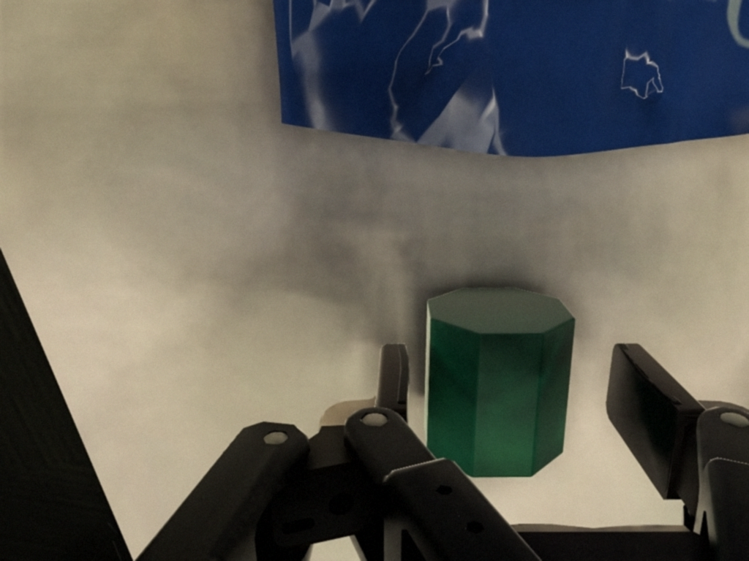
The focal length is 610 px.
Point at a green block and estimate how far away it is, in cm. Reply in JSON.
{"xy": [489, 358], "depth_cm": 14.7}
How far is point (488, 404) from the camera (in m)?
0.150
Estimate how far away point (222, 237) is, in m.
0.178
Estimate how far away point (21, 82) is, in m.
0.167
